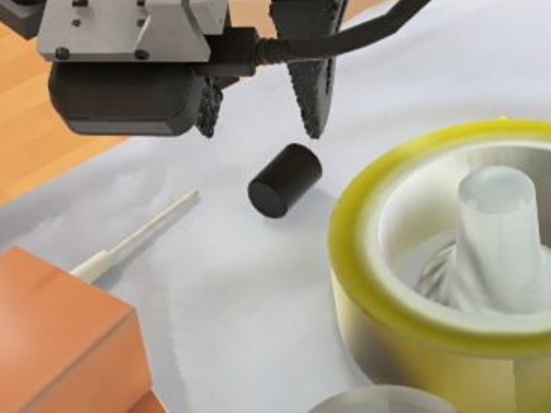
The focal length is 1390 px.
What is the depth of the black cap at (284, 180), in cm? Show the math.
Real size: about 3.0 cm
Edge pixels: (256, 209), (312, 153)
Size in pixels = sqrt((312 - 256)^2 + (209 - 153)^2) = 79 px
Distance = focal length * real size / size in pixels = 1390 * 3.0 / 79 = 52.8 cm
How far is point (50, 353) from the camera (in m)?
0.33
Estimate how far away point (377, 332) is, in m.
0.43
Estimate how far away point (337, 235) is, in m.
0.46
